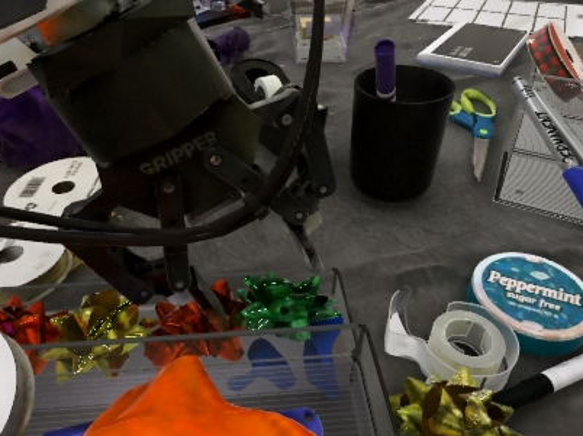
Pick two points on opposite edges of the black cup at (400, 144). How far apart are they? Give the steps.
Actual size ≈ 12.7 cm
Endpoints: (396, 203), (406, 65)
Apparent size = √((406 − 396)² + (203 − 65)²) = 138 px
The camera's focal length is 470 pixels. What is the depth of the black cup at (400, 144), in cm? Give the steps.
Depth = focal length × actual size ÷ apparent size = 470 × 12.7 ÷ 138 = 43.3 cm
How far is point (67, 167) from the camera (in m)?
0.454
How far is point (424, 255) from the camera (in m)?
0.364
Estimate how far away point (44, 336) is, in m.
0.309
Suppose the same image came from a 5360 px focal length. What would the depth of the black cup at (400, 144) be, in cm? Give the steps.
Depth = focal length × actual size ÷ apparent size = 5360 × 12.7 ÷ 138 = 493.3 cm
